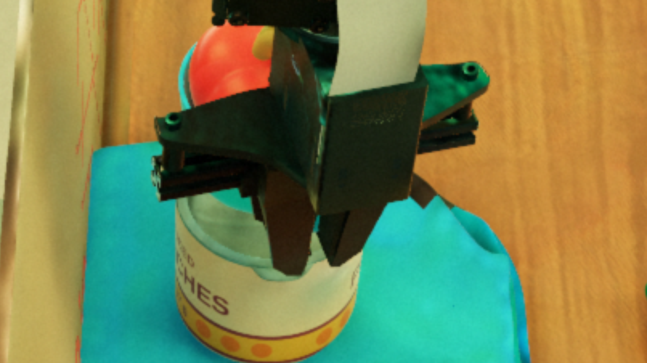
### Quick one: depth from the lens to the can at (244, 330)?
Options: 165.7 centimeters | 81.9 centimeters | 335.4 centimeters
81.9 centimeters

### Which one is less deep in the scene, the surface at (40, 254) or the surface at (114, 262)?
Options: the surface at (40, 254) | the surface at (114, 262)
the surface at (40, 254)

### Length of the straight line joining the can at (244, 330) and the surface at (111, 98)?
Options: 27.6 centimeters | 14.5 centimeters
14.5 centimeters

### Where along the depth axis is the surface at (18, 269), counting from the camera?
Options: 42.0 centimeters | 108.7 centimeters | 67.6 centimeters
67.6 centimeters

